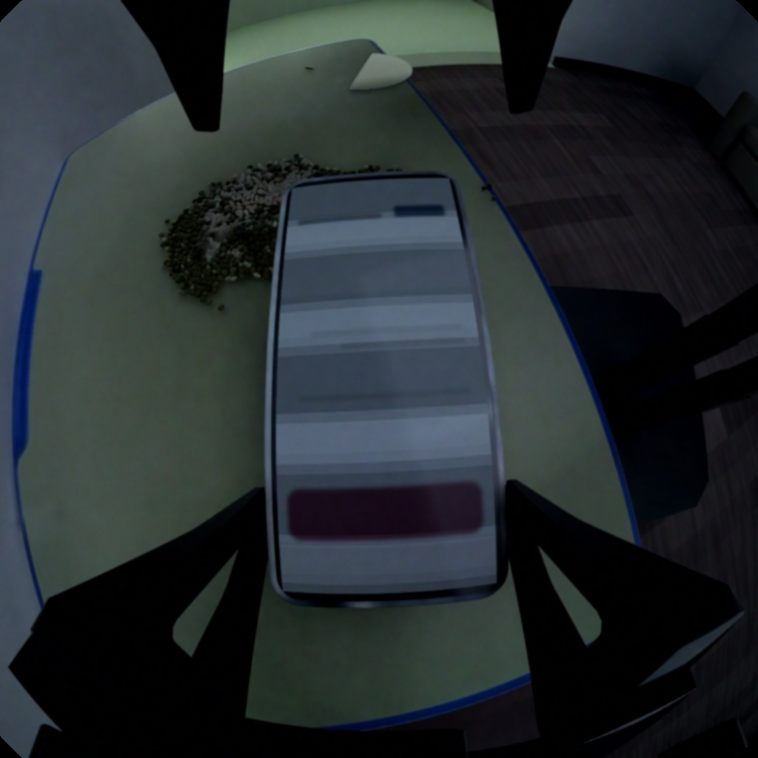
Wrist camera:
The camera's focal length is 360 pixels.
Compared with the jaws, the flat half disc @ (372, 78) is off to the left.
Along the tool axis, the flat half disc @ (372, 78) sits beyond the tool tip by 30.5 cm.
As shown by the wrist cam, the gripper reaches the flat half disc @ (372, 78) in aim by moving up.
